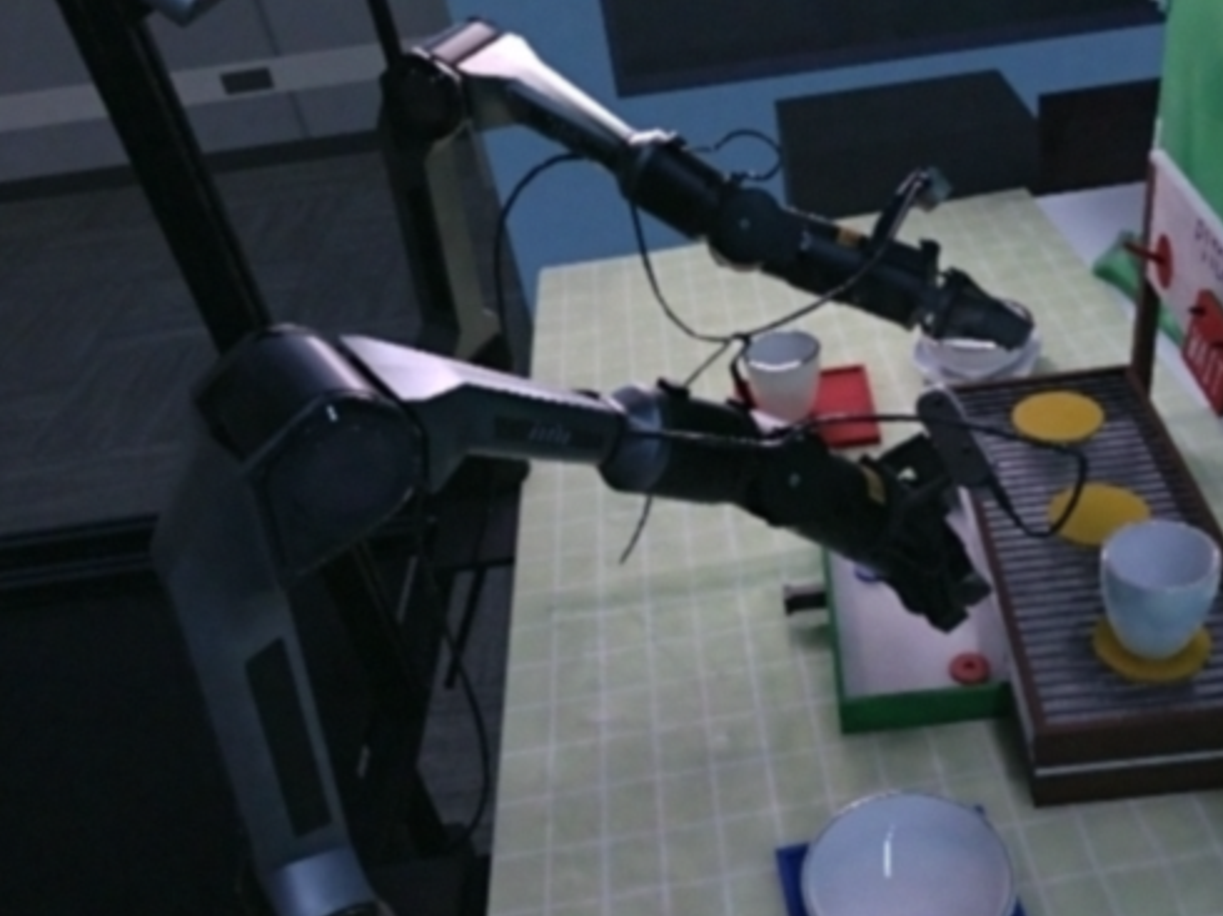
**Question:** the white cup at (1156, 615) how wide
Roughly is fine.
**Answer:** 3 inches.

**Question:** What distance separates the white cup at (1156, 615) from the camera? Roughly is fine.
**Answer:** 29 inches.

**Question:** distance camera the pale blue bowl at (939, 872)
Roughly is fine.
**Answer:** 29 inches.

